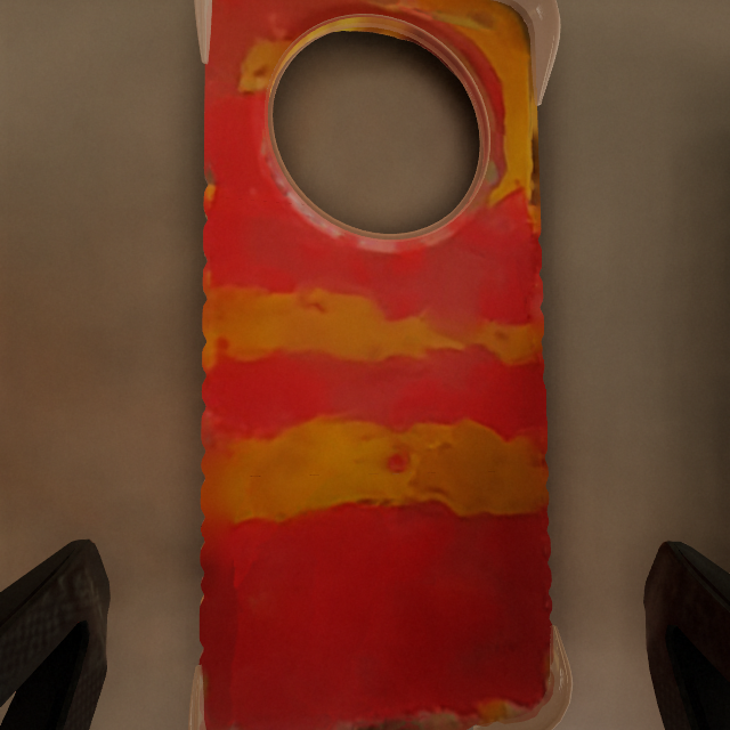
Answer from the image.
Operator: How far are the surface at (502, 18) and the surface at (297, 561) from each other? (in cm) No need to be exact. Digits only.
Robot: 13
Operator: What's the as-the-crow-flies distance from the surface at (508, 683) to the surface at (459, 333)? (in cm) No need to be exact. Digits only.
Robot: 8
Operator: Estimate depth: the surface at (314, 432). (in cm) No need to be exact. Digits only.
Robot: 12
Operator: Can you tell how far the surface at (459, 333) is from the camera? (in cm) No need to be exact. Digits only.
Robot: 12
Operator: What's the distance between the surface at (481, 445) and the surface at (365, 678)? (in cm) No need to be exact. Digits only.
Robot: 5
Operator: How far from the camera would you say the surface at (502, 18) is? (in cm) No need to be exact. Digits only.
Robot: 13
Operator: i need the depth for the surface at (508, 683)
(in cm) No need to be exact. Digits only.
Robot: 12
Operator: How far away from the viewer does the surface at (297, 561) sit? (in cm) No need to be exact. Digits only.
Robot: 11
